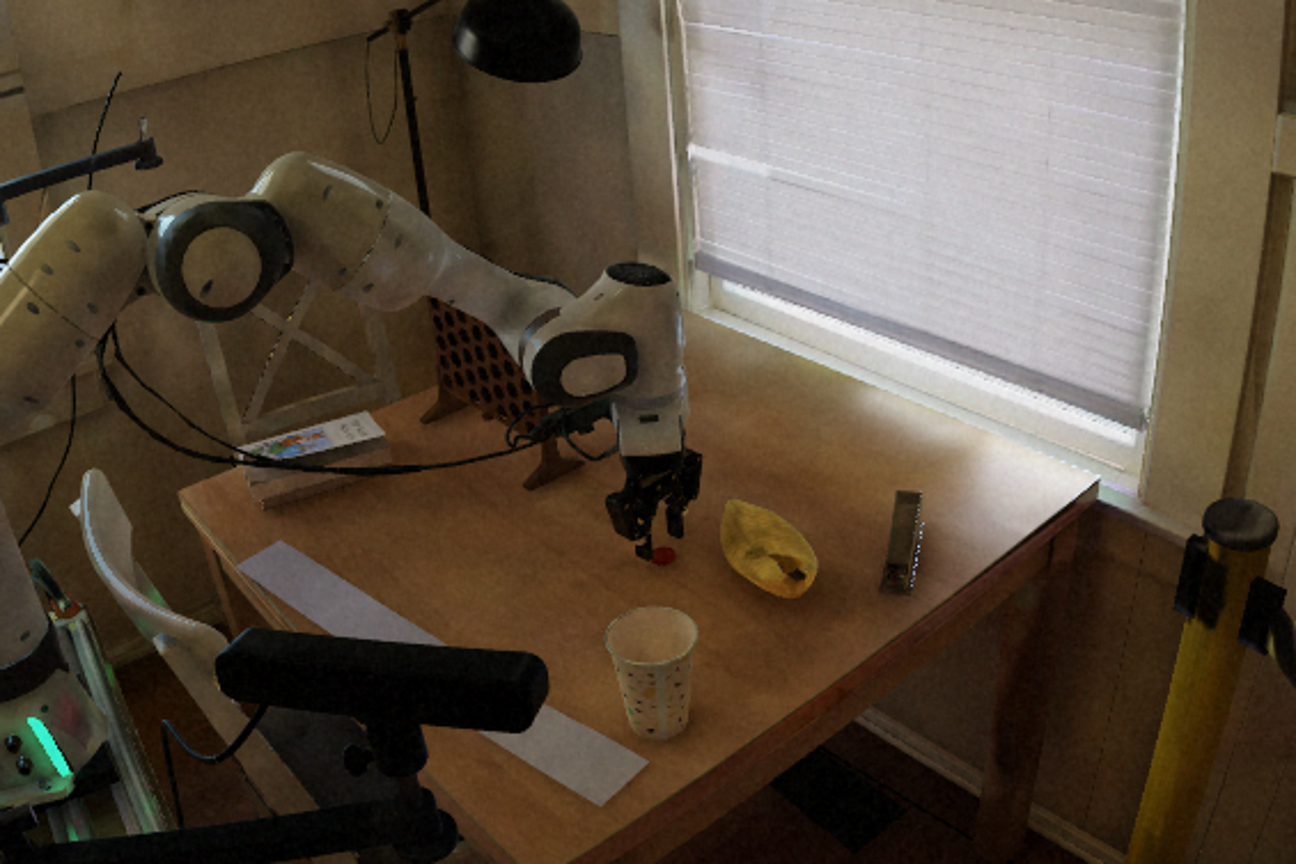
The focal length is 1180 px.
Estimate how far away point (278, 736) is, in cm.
148.2
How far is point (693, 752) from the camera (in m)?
1.088
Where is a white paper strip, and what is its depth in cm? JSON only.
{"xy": [303, 587], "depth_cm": 136.7}
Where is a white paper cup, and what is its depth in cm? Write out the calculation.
Location: (654, 700)
Opposite edges: (651, 607), (651, 740)
Size in the image = 740 - 607 = 133 px
Actual size ≈ 13.2 cm
Distance = focal length * actual size / size in the image = 1180 * 13.2 / 133 = 117.1 cm
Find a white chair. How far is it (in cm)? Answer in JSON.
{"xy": [147, 606], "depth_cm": 107.5}
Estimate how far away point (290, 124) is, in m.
2.289
